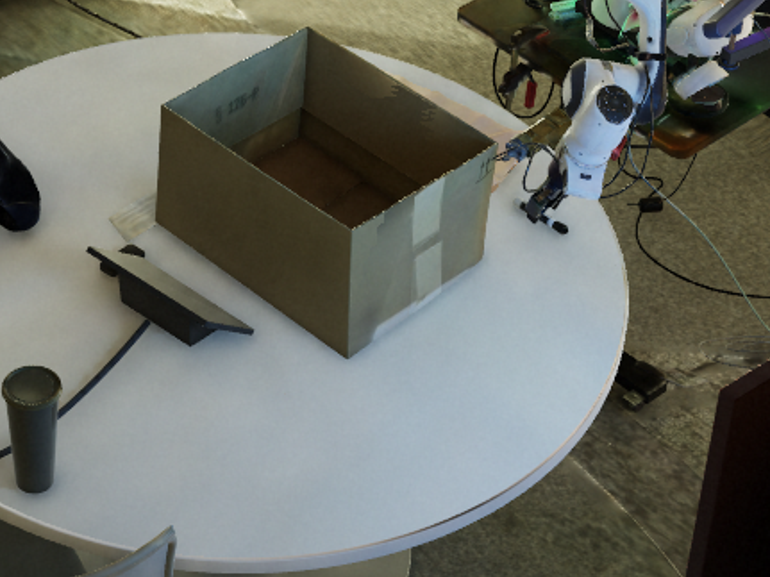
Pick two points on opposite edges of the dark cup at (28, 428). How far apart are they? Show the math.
Real span ≈ 7.2 cm
Opposite edges: (9, 428), (56, 428)
Span in the image = 56 − 9 = 47 px
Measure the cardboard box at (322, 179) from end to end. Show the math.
Real span ≈ 57.0 cm
Opposite edges: (194, 87), (459, 278)
Span in the image = √((459 − 194)² + (278 − 87)²) = 327 px
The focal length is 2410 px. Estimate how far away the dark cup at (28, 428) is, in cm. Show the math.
Distance = focal length × real span / span in the image = 2410 × 7.2 / 47 = 369.2 cm
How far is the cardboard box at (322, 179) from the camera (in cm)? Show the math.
Distance = focal length × real span / span in the image = 2410 × 57.0 / 327 = 420.1 cm
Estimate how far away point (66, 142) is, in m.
4.497
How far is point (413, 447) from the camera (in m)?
3.905
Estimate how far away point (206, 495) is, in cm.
380.2
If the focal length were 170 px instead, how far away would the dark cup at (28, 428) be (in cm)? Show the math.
Distance = focal length × real span / span in the image = 170 × 7.2 / 47 = 26.0 cm
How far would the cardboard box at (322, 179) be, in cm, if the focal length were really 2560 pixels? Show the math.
Distance = focal length × real span / span in the image = 2560 × 57.0 / 327 = 446.2 cm
